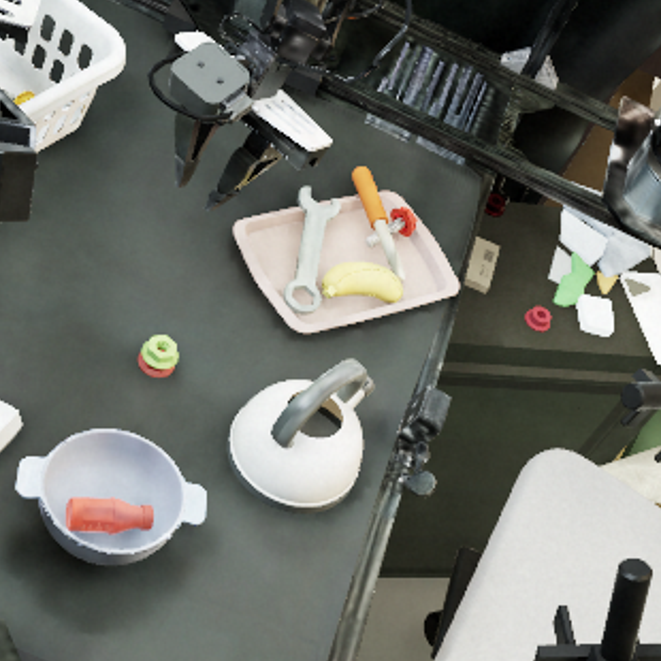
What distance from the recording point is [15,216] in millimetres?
811

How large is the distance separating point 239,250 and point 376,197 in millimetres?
165

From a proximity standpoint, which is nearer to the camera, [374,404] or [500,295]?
[374,404]

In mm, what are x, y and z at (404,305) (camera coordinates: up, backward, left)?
(25, -1386, -75)

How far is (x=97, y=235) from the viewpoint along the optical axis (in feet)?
4.36

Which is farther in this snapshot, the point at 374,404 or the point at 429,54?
the point at 429,54

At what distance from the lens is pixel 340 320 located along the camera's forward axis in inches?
52.91

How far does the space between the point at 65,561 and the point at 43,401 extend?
0.16 meters

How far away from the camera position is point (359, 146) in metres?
1.54

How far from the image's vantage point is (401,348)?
1.37 metres

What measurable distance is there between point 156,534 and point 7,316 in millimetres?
262

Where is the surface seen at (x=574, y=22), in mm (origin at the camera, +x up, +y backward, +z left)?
(374, -1672, -298)

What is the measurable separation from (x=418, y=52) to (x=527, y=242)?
28.7 cm

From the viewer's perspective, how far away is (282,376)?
4.245 feet

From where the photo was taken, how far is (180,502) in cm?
111.0

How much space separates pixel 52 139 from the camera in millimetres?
1367
